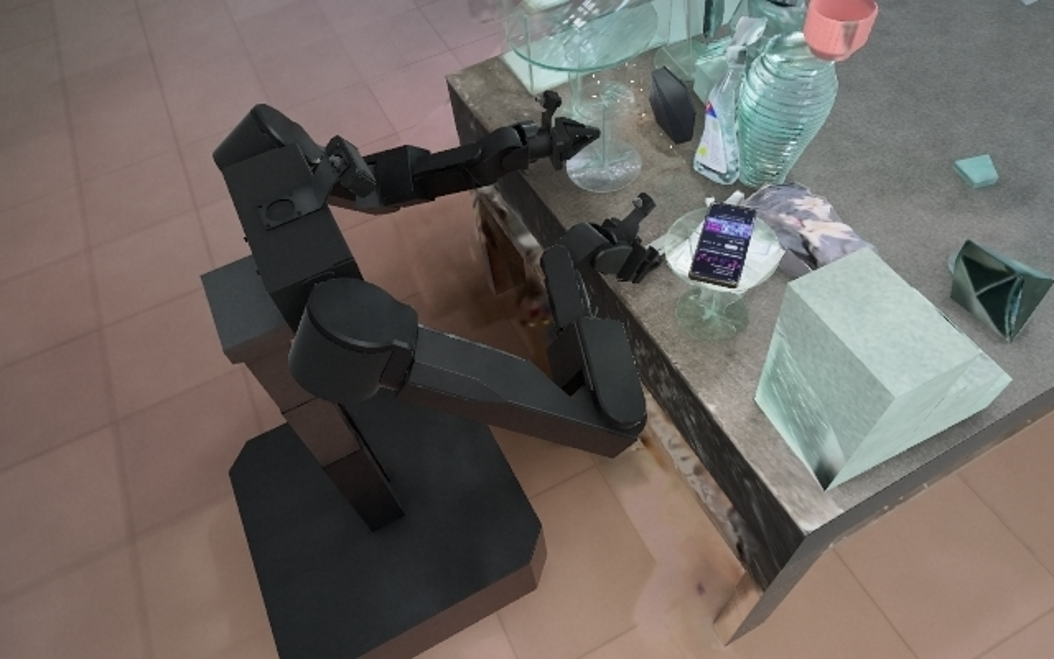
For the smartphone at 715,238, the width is 73 mm.
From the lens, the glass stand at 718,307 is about 1150 mm away.
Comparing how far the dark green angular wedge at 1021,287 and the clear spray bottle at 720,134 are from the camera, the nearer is the dark green angular wedge.
